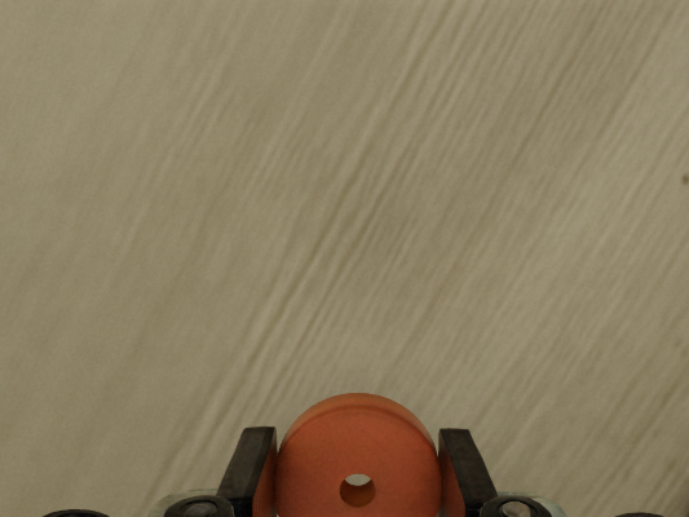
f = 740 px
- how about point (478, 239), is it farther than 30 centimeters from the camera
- No.
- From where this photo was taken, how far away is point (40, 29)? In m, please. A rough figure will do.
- The camera is 0.22 meters from point (40, 29).
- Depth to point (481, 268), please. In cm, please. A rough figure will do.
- Maybe 23 centimeters.
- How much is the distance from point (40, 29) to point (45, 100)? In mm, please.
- They're about 20 millimeters apart.
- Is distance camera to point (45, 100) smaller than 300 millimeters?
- Yes.
